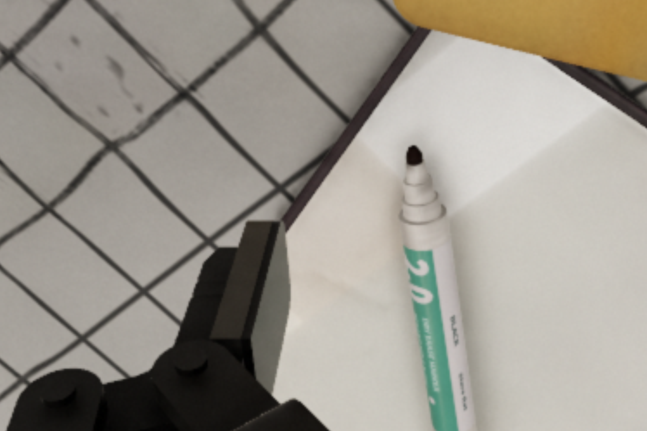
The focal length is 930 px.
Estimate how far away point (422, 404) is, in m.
0.37
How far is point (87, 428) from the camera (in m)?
0.13
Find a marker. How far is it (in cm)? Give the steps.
Pixel: (445, 381)
Opposite edges: (412, 300), (458, 293)
Apparent size = √((458 − 412)² + (300 − 293)²) = 47 px
True size ≈ 1.6 cm
Distance = focal length × true size / apparent size = 930 × 1.6 / 47 = 31.7 cm
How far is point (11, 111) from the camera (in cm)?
33.1
